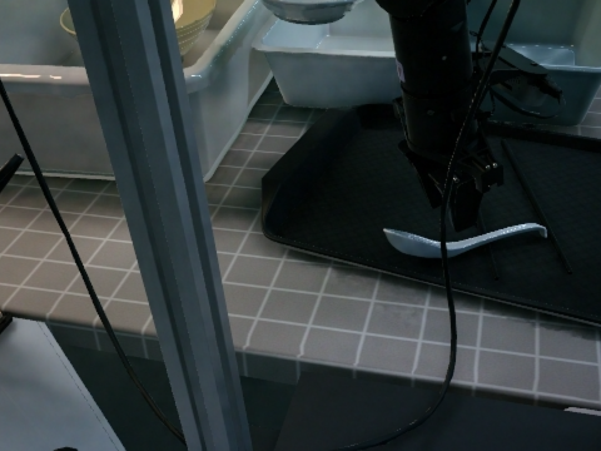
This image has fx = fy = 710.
deeper object, the spoon at 402,238 vs the point at 115,143: The spoon at 402,238
the point at 128,74 or the point at 231,415 in front: The point at 128,74
the point at 534,427–the spoon at 402,238 distance: 20.6 cm
the point at 531,402 or the point at 107,28 farther away: The point at 531,402
true distance the point at 531,402 to the point at 565,31: 67.8 cm
distance camera to the point at 534,427: 51.2 cm
lens-to-point at 565,31 distance: 103.4 cm
